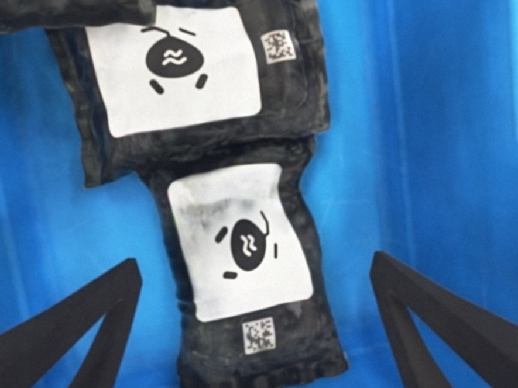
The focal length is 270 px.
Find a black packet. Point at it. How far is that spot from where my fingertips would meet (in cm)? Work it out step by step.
Where the fingertips would meet: pixel (256, 266), depth ≈ 10.9 cm
Black packet: pixel (256, 309), depth ≈ 12.3 cm
Forward = object depth - fingertip depth = 12.3 - 10.9 = 1.4 cm
Right of the fingertips ≈ 0.0 cm
Down from the fingertips ≈ 2.4 cm
Distance = √(forward² + right² + down²) = √(1.4² + 0.0² + 2.4²) = 2.8 cm
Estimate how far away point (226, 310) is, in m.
0.121
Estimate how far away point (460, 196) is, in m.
0.114
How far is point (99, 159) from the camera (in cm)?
12.5
